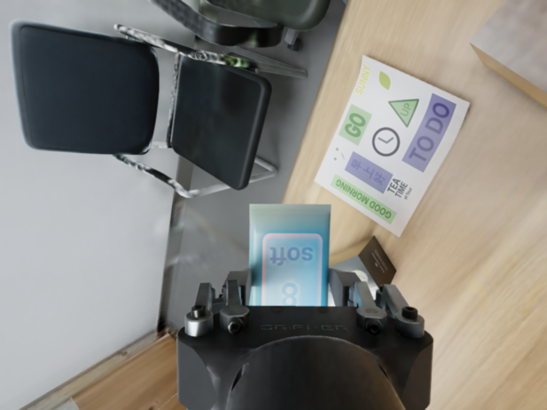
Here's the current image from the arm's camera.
1. Am I to the right of the white printed paper sheet at pixel (398, 108), meaning I should slide left?
1. Yes
2. No
2
2. Suppose you drive the end effector forward by 10 centimetres. Would you still come up short of the white printed paper sheet at pixel (398, 108)?
1. No
2. Yes
2
3. How much higher or lower than the tool line is the white printed paper sheet at pixel (398, 108), as seen by the wrist camera?
1. up: 15.7 centimetres
2. down: 15.7 centimetres
1
